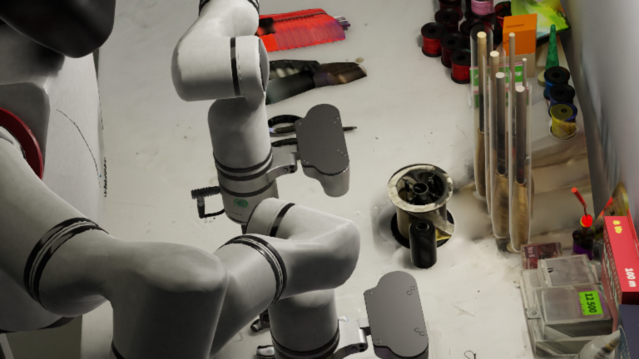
What's the camera depth reading for the clear box @ (558, 317)? Round it.
=> 1.8 m
What's the camera depth reading for the red utility knife @ (291, 30)? Round it.
=> 2.2 m
What's the camera depth reading for the long rod @ (517, 220)? Round it.
=> 1.9 m
What's the camera depth reading for the spot at (434, 197)? Round it.
=> 1.9 m
What's the camera depth reading for the black handled pliers @ (301, 76)? Round it.
=> 2.1 m
What's the camera depth reading for the red float @ (587, 223)? Round it.
=> 1.8 m
